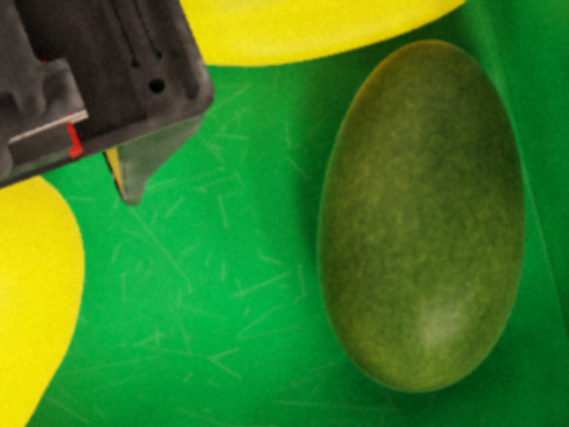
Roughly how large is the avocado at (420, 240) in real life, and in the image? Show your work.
True size ≈ 9.8 cm
Edge pixels: (420, 41), (420, 392)
Size in the image = 392 - 41 = 351 px
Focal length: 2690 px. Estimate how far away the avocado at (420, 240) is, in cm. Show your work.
Distance = focal length × true size / size in the image = 2690 × 9.8 / 351 = 75.1 cm
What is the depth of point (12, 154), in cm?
56.6
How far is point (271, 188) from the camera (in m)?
0.77
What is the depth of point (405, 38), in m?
0.78
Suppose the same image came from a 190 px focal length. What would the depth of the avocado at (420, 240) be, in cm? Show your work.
Distance = focal length × true size / size in the image = 190 × 9.8 / 351 = 5.3 cm
